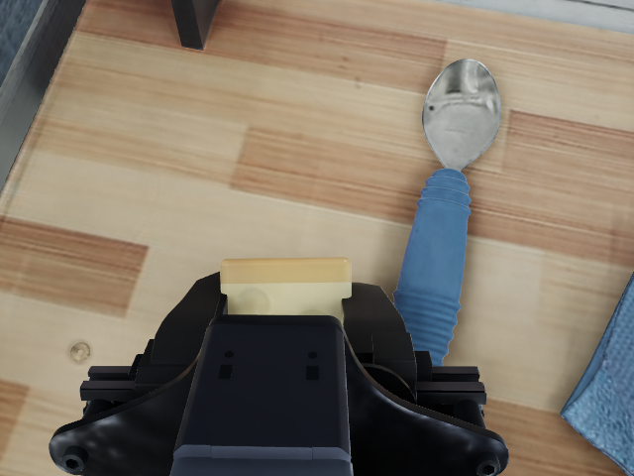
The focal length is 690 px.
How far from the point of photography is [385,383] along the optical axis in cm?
15.7

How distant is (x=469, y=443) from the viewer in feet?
0.496

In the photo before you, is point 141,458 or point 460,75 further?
point 460,75

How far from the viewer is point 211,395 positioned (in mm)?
118

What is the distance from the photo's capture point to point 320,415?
114 mm

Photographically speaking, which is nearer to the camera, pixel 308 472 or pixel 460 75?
pixel 308 472

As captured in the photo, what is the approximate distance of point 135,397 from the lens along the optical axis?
0.168 metres

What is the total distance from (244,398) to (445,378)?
7.2cm

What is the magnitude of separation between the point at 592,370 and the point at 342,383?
0.485 feet

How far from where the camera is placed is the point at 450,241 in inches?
9.55

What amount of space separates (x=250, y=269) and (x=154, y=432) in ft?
0.184

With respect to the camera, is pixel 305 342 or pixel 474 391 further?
pixel 474 391

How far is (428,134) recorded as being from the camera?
0.902ft

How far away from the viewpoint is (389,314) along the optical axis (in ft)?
0.600

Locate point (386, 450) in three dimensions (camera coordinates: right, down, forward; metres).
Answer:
(0.015, 0.047, 0.152)

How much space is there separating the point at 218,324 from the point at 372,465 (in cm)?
4.9

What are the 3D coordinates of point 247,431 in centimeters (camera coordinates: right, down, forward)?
(-1.1, 3.1, 11.0)
